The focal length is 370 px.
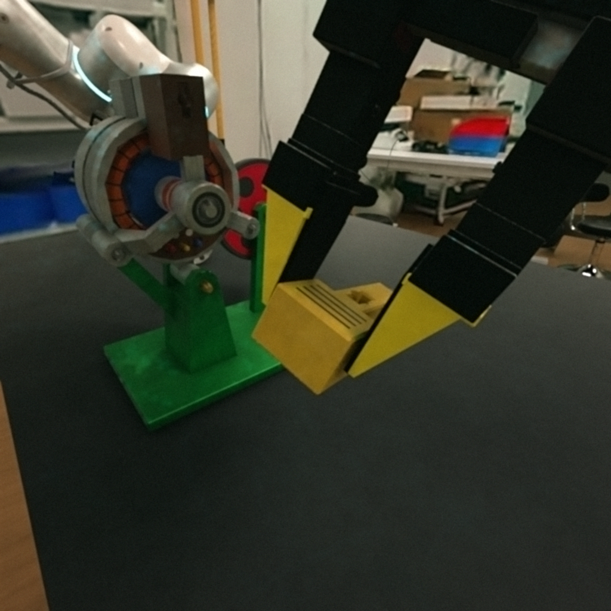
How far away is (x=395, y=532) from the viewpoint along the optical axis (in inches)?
8.57

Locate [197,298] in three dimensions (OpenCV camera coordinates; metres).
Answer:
(-0.089, -0.006, 0.306)

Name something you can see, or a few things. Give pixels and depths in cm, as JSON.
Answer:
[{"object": "housing", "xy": [173, 127], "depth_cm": 20.2}]

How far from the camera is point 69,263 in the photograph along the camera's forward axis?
0.607 m

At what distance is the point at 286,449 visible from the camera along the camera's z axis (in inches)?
10.68

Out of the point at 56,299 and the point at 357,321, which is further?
the point at 56,299

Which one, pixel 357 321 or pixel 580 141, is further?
pixel 357 321

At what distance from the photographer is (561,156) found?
0.080 m

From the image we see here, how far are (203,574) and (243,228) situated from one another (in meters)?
0.204

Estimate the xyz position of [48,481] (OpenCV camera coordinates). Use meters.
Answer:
(-0.172, 0.117, 0.247)

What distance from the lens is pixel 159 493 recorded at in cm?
23.9

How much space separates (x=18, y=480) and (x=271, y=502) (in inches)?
50.33

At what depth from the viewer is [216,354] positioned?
339mm

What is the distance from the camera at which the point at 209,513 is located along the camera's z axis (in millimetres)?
228

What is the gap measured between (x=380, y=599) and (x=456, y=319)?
175 mm

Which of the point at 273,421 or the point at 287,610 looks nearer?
the point at 287,610

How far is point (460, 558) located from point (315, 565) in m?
0.081

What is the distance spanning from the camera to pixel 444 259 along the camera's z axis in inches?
3.49
